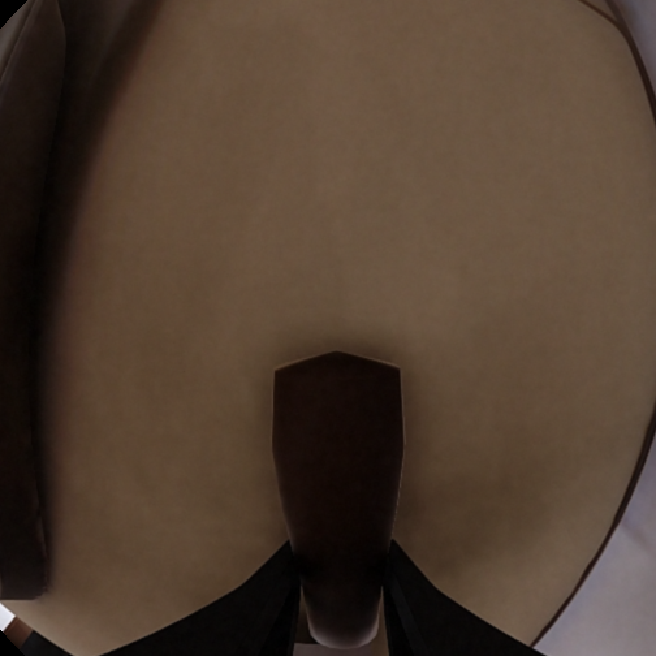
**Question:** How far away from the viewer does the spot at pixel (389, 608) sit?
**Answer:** 6.3cm

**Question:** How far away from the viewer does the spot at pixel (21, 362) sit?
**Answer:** 8.4cm

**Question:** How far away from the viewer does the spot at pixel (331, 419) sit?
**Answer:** 5.6cm

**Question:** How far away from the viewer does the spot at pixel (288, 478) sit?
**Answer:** 6.1cm

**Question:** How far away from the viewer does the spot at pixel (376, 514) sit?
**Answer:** 6.0cm

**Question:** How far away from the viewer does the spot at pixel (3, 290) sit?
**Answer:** 7.0cm

